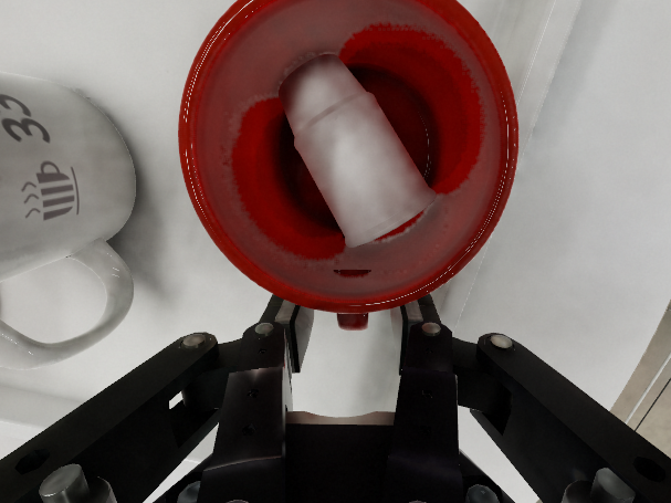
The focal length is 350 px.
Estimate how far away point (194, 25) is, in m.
0.154
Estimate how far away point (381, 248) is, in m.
0.150
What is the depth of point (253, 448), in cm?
6.1
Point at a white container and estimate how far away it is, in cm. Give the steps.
Position in the image: (329, 139)
Edges: (296, 68), (396, 227)
Span in pixels = sqrt((396 - 296)^2 + (227 - 68)^2) = 188 px
Real span ≈ 6.9 cm
Distance from the camera = focal length * real span / span in pixels = 350 * 6.9 / 188 = 12.8 cm
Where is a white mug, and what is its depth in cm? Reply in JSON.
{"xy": [27, 203], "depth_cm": 11.9}
